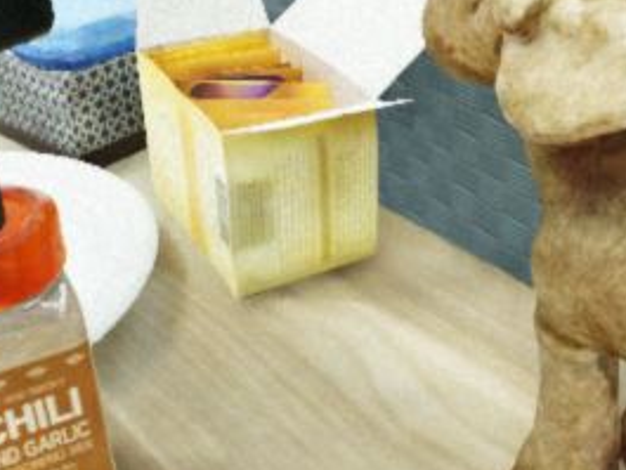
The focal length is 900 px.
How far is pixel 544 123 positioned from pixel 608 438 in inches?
4.06

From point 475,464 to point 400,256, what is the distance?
0.128 m

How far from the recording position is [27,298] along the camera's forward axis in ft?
0.800

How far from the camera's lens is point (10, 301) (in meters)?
0.241

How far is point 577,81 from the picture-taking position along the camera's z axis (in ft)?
0.670

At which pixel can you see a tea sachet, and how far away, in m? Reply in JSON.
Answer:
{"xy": [275, 74], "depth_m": 0.419}

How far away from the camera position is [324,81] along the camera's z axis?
417 mm

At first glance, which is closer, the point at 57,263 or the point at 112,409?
the point at 57,263

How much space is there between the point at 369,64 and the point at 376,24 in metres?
0.025

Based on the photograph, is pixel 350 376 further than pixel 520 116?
Yes

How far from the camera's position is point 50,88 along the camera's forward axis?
1.552 feet

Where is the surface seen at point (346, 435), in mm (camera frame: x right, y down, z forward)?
(12, 70, 321)

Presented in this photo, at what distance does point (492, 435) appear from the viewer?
1.038 ft

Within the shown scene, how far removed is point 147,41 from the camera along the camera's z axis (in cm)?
43.3

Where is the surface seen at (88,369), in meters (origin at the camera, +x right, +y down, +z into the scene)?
(-0.063, 0.038, 0.263)

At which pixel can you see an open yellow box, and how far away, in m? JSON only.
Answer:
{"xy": [324, 168], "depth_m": 0.375}

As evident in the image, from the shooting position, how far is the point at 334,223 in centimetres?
39.2

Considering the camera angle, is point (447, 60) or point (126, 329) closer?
point (447, 60)

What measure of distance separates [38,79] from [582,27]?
1.100 feet
